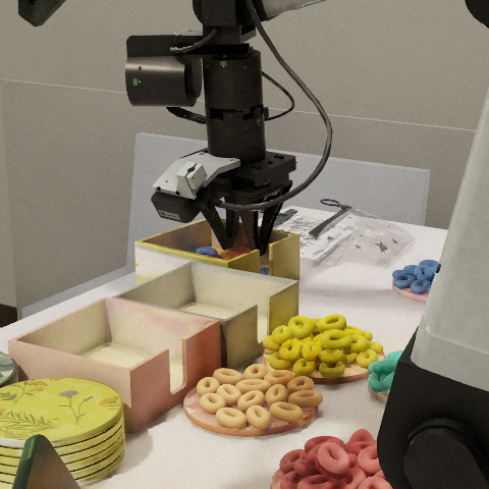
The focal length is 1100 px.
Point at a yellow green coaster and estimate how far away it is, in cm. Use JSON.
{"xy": [84, 451], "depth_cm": 70.8}
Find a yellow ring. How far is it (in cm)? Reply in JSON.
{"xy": [330, 374], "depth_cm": 86.4}
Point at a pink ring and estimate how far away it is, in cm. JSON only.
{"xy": [323, 454], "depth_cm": 68.8}
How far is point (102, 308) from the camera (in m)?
0.915
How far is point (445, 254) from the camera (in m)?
0.473
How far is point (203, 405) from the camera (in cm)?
80.6
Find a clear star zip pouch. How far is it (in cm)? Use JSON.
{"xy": [345, 222], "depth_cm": 121.6}
